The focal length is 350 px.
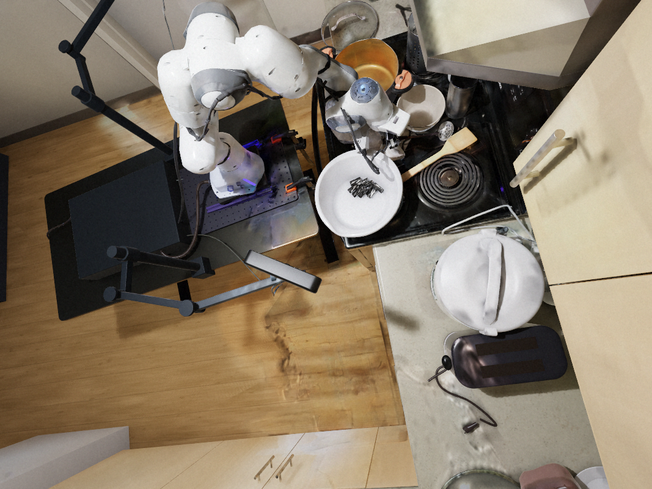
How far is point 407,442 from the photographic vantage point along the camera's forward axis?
1.620 metres

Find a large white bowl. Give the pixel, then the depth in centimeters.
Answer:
(338, 205), 126.1 centimeters

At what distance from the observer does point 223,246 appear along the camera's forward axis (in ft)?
4.547

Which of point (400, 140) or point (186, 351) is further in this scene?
point (186, 351)

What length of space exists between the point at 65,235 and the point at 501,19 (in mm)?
1814

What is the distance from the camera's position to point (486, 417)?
3.670 feet

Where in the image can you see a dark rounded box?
(523,364)

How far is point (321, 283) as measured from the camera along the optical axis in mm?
2165

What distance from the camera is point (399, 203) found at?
1.093m

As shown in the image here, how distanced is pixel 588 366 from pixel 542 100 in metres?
0.677

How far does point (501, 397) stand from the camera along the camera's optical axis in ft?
3.673

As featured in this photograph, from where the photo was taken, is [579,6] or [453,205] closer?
[579,6]

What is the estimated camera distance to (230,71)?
690mm

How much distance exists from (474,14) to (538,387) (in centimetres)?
108.7

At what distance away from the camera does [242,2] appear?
2.222 meters

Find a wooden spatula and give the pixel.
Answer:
(455, 143)

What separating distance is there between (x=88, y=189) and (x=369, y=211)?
1283 millimetres

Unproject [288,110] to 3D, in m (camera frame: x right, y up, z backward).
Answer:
(-0.259, 0.908, -2.404)

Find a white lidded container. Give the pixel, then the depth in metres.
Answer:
(507,295), 0.937 metres

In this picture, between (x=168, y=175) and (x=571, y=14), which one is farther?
(x=168, y=175)

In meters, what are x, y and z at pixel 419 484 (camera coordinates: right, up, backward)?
(0.290, -0.752, -1.128)
